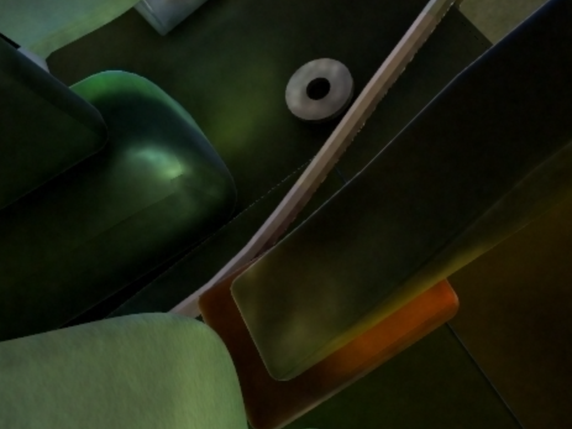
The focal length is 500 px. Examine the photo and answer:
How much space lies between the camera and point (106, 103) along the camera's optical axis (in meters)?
0.123

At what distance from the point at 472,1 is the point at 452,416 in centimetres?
106.3

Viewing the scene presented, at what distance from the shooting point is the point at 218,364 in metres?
0.069

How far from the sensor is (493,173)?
6.8 cm

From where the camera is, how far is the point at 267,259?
9.1 centimetres

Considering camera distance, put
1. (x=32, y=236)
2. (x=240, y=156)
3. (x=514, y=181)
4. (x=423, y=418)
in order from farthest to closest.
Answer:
(x=240, y=156) → (x=32, y=236) → (x=423, y=418) → (x=514, y=181)

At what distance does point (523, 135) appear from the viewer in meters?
0.066

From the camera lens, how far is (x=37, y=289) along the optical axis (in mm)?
117

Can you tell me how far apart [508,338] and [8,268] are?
10.6 centimetres

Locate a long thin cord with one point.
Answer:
[428, 21]

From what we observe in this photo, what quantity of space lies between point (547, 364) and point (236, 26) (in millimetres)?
127

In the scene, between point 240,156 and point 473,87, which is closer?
point 473,87

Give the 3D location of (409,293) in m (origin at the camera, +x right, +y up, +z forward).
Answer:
(0.021, -0.013, 0.082)

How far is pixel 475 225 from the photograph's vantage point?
0.072 metres

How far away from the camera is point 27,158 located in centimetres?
10.9

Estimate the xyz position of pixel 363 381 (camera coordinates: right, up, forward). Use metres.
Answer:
(0.015, -0.032, 0.095)

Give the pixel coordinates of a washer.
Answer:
(313,74)

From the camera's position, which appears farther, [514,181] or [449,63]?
[449,63]

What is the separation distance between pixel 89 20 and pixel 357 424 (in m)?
0.084
